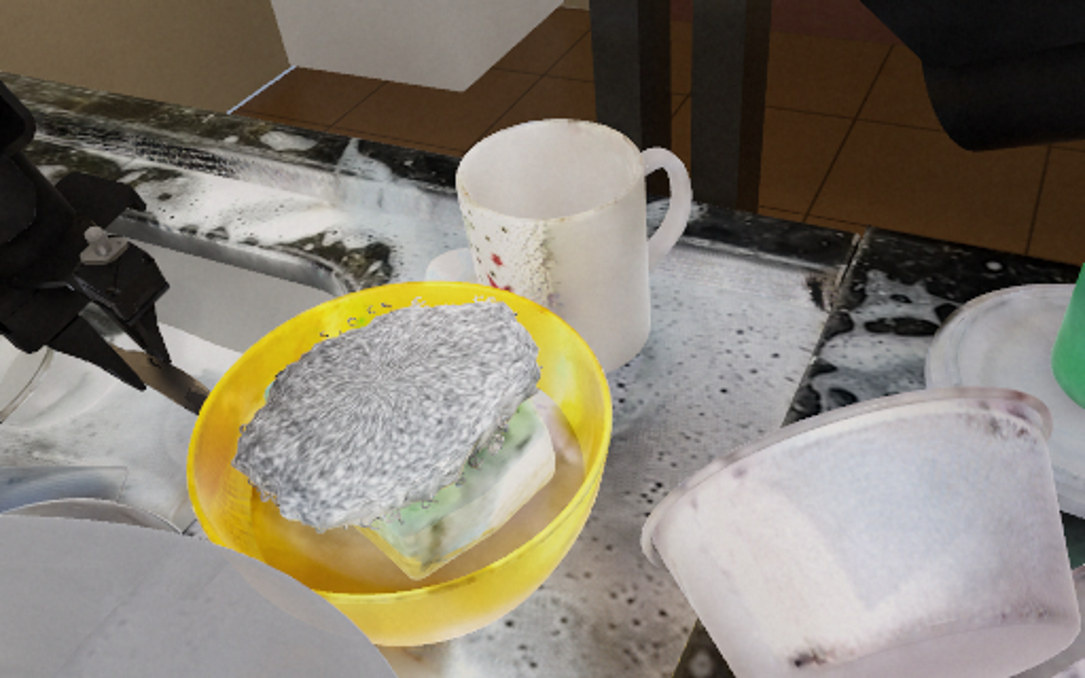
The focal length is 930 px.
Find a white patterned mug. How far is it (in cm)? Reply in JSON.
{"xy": [564, 240], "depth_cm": 36.5}
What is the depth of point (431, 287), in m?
0.359
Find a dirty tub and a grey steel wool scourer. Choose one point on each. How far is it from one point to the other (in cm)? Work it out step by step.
Dirty tub: pixel (956, 530), depth: about 21.5 cm
Grey steel wool scourer: pixel (374, 405), depth: about 28.7 cm
Offset across the image: about 15.0 cm
Depth offset = 28.7 - 21.5 = 7.2 cm
Distance = sqrt(offset across the image^2 + depth offset^2) = sqrt(15.0^2 + 7.2^2) = 16.6 cm
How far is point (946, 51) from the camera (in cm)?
38.0
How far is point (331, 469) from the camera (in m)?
0.277
